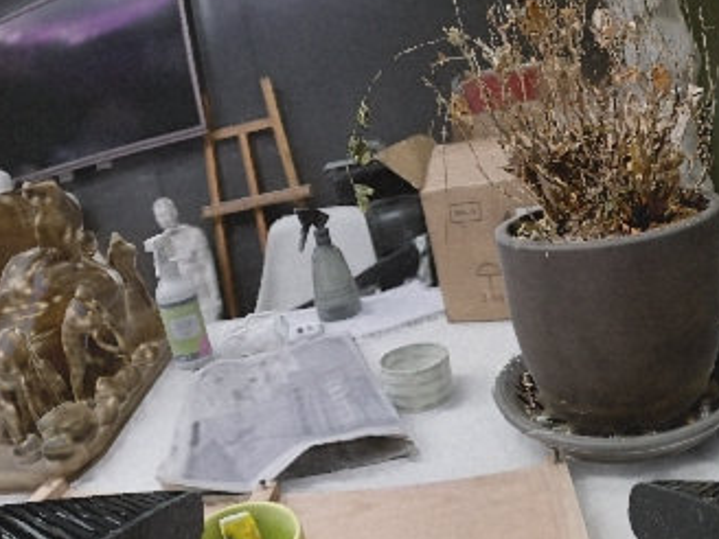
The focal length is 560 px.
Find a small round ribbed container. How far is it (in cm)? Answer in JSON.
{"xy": [421, 380], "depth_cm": 60.7}
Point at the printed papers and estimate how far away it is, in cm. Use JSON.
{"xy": [286, 397], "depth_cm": 69.3}
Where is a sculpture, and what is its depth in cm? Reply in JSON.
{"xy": [20, 307], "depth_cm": 69.6}
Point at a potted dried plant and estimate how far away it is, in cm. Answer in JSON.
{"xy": [614, 296], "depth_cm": 41.8}
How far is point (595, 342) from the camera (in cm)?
43.5
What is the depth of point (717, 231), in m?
0.424
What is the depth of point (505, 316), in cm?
83.3
